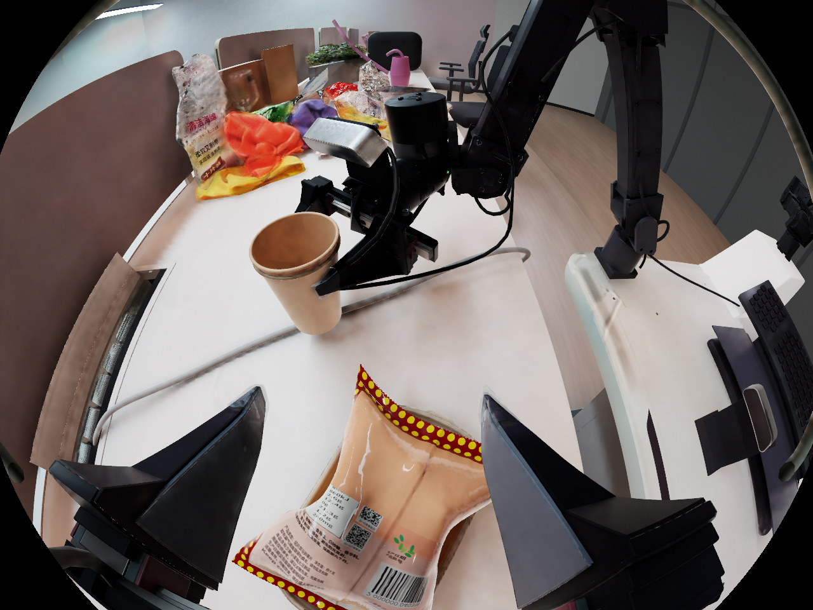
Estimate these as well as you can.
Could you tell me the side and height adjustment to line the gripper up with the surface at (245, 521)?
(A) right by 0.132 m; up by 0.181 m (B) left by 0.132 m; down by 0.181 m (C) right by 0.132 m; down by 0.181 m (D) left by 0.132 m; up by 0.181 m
B
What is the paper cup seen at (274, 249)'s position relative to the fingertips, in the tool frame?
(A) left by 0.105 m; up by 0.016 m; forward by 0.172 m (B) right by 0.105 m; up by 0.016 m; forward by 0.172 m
A
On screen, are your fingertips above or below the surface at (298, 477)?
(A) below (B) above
B
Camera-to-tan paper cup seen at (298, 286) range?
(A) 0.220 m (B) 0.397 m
A
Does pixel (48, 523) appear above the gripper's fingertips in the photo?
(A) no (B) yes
A
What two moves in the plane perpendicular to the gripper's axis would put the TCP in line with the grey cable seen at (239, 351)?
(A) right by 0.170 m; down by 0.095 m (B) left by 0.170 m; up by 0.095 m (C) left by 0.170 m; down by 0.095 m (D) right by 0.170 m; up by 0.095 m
C
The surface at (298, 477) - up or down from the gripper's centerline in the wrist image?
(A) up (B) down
B
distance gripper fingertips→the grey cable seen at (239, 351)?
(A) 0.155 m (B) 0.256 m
B
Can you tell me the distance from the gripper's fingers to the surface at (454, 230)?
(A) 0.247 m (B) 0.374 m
B
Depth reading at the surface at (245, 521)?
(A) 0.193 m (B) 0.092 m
A
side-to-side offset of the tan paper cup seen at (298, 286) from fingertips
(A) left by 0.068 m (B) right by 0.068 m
A
